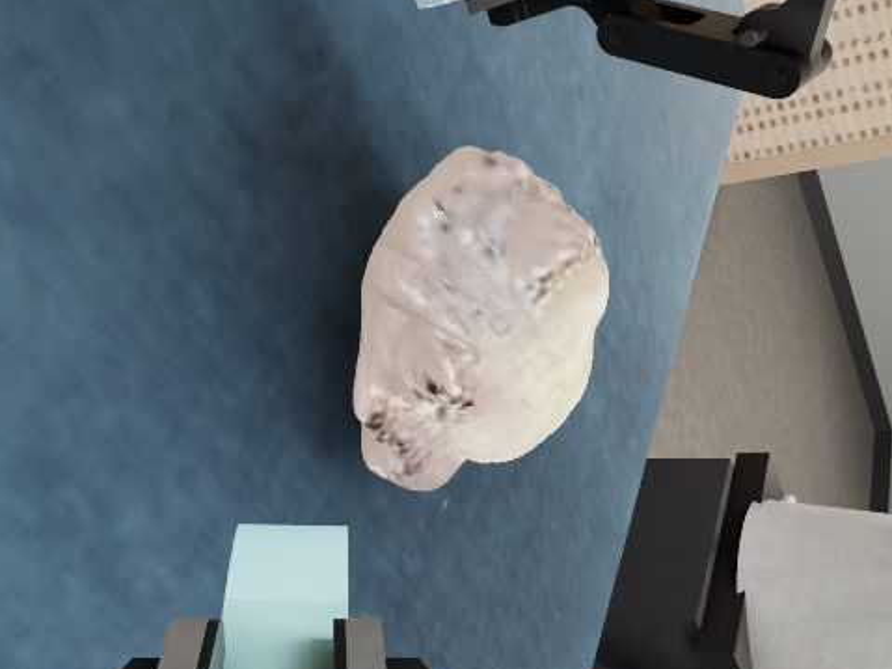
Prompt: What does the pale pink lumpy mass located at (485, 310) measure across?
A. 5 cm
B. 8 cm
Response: B

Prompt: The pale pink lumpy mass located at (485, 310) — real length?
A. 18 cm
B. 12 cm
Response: B

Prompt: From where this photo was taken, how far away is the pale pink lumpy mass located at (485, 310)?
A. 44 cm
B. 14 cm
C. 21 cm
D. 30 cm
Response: D

